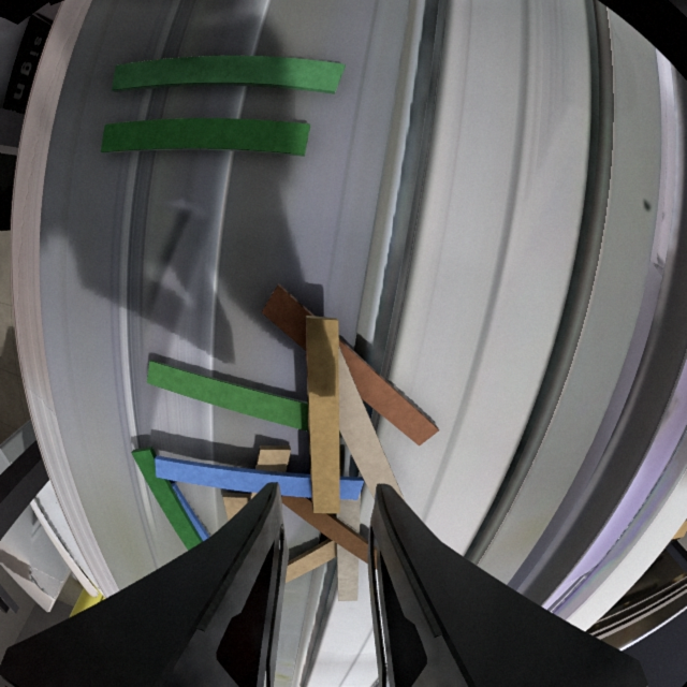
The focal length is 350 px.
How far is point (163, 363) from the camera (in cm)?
12.1
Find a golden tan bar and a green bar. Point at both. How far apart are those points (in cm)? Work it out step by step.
Golden tan bar: at (325, 450), depth ≈ 12.4 cm
Green bar: at (156, 377), depth ≈ 12.0 cm
Offset across the image ≈ 7.0 cm
Depth offset = 12.4 − 12.0 = 0.4 cm
Total distance = √(offset across the image² + depth offset²) = √(7.0² + 0.4²) = 7.0 cm
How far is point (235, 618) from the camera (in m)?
0.064
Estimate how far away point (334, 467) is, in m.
0.127
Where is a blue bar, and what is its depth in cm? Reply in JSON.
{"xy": [303, 483], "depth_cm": 13.3}
